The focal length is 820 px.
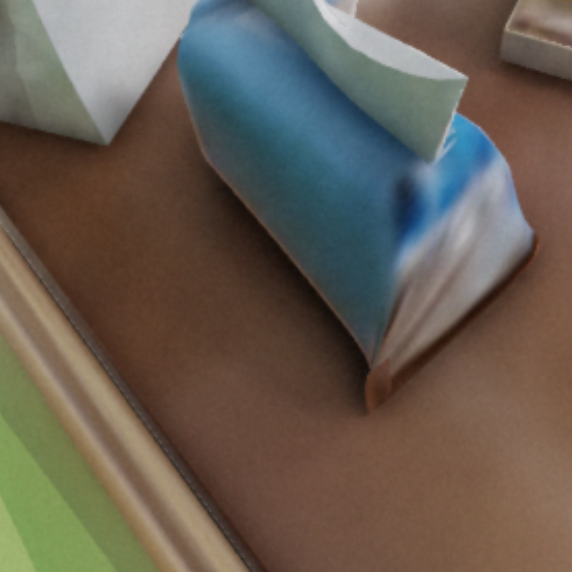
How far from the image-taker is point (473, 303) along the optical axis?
325 millimetres

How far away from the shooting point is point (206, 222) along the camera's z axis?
366mm

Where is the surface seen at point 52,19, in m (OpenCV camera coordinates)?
(-0.093, -0.106, 0.323)

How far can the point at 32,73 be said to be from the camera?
0.36 metres

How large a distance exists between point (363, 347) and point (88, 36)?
17.7 cm

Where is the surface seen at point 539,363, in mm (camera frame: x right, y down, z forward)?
(99, 30, 323)

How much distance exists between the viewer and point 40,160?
390mm

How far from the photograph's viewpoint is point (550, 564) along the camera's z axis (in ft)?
0.95

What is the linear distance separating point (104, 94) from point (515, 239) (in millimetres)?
194

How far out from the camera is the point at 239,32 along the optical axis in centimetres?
29.9

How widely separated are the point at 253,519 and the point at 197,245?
0.393 ft

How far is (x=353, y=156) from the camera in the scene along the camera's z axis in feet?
0.89

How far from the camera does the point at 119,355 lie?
1.116 ft

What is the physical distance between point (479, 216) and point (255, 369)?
10.8 cm
